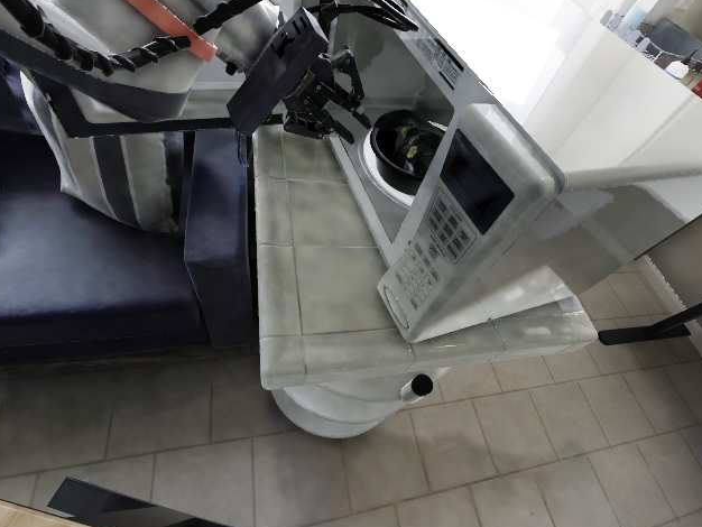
Say which is nearer to the lens: the soap bottle at (635,15) or the surface at (258,89). Reply in plain English.
The surface at (258,89) is nearer the lens.

Tell me if the surface at (188,482) is beyond 300cm from the camera.
no

Need the closer of the surface at (151,269) and the surface at (185,11) to the camera. Reply in plain English.
The surface at (185,11), I think.

